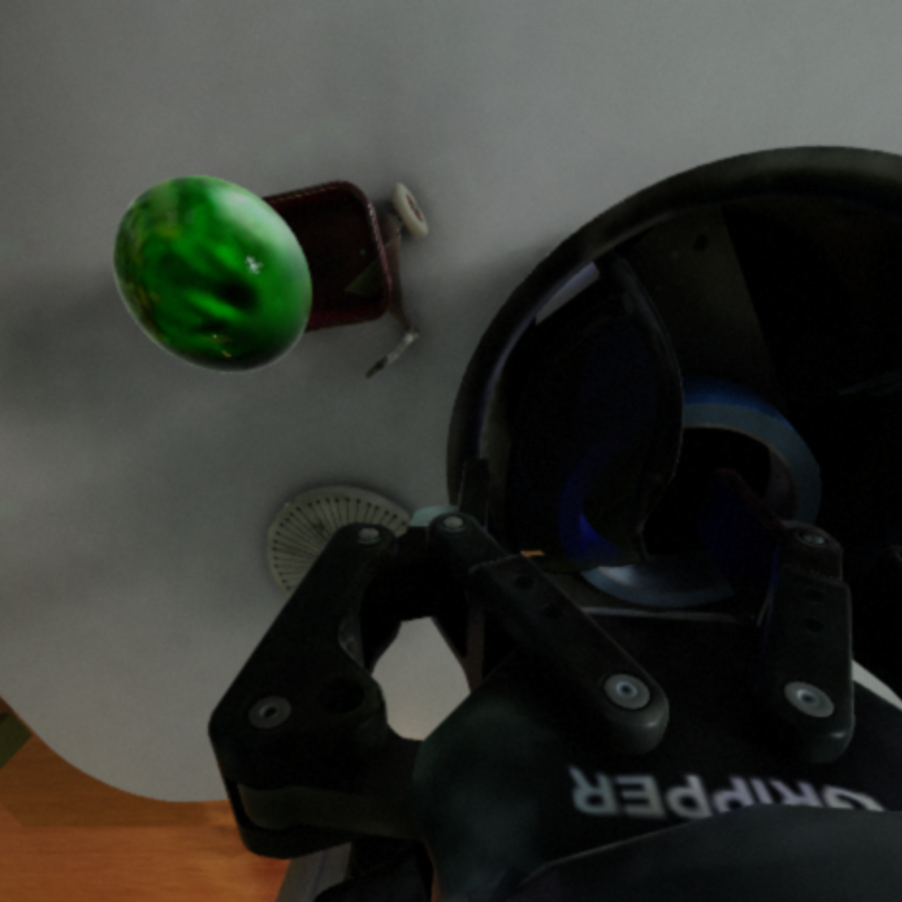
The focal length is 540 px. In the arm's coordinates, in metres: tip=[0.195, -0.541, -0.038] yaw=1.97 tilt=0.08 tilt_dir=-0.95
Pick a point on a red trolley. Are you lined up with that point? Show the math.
Red trolley: at (349, 268)
Spot straight below the gripper: (586, 461)
Gap right in the image ~ -0.100 m
Gap up in the image ~ 0.050 m
Image right, in the arm's axes = (cos(yaw), sin(yaw)) = (cos(1.97), sin(1.97)) = (-0.389, 0.921)
Image up, in the arm's axes = (-sin(yaw), cos(yaw)) = (-0.921, -0.389)
Move = gap right * image right + gap up * image up = -0.100 * (-0.389, 0.921) + 0.050 * (-0.921, -0.389) = (-0.007, -0.112) m
New position = tip + move = (0.195, -0.541) + (-0.007, -0.112) = (0.188, -0.653) m
Length of the move = sqrt((-0.007)**2 + (-0.112)**2) = 0.112 m
Lined up (within 0.02 m)? 0.112 >= 0.02, so no
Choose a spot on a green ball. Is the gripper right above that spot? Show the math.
Green ball: at (238, 282)
Spot straight below the gripper: (586, 461)
Gap right in the image ~ -0.115 m
Gap up in the image ~ 0.052 m
Image right, in the arm's axes = (cos(yaw), sin(yaw)) = (cos(1.97), sin(1.97)) = (-0.389, 0.921)
Image up, in the arm's axes = (-sin(yaw), cos(yaw)) = (-0.921, -0.389)
Move = gap right * image right + gap up * image up = -0.115 * (-0.389, 0.921) + 0.052 * (-0.921, -0.389) = (-0.003, -0.126) m
New position = tip + move = (0.195, -0.541) + (-0.003, -0.126) = (0.192, -0.667) m
Length of the move = sqrt((-0.003)**2 + (-0.126)**2) = 0.126 m
Lined up (within 0.02 m)? 0.126 >= 0.02, so no
